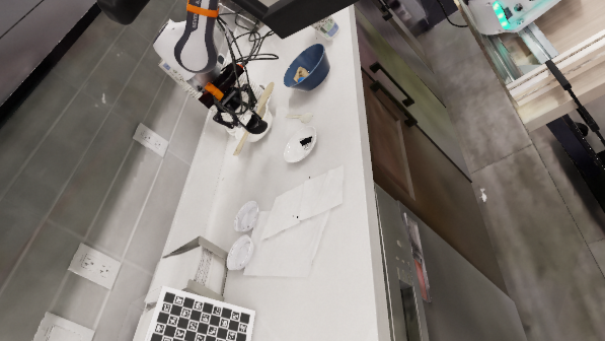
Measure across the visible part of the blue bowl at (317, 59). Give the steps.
Physical span: about 15.7 cm
Edges: (290, 88), (326, 52)
Span in pixels = sqrt((326 - 290)^2 + (88 - 52)^2) = 51 px
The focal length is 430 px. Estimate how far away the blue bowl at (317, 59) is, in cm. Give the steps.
Distance = focal length * physical span / span in pixels = 430 * 15.7 / 51 = 132.4 cm
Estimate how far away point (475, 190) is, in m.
1.765
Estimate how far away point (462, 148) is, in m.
1.945
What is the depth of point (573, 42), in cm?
91.0
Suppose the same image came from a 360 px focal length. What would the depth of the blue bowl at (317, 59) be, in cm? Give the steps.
Distance = focal length * physical span / span in pixels = 360 * 15.7 / 51 = 110.8 cm
